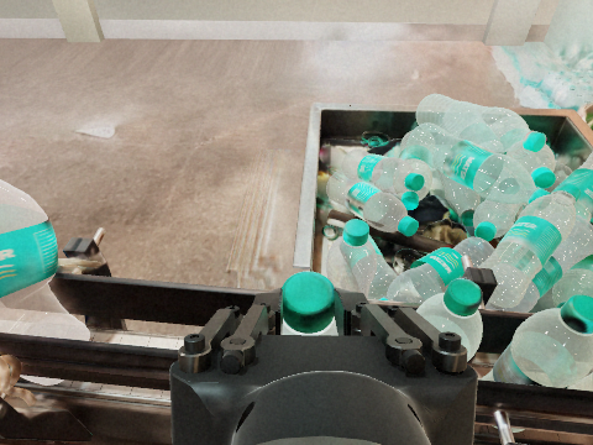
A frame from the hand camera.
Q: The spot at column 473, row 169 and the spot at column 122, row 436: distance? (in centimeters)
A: 68.5 centimeters
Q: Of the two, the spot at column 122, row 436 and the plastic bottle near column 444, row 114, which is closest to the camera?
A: the spot at column 122, row 436
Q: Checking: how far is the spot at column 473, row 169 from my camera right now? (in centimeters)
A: 67.7 centimeters
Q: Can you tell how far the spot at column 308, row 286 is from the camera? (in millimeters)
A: 223 millimeters
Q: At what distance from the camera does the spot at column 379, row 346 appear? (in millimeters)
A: 139 millimeters
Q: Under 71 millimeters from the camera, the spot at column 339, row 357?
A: no
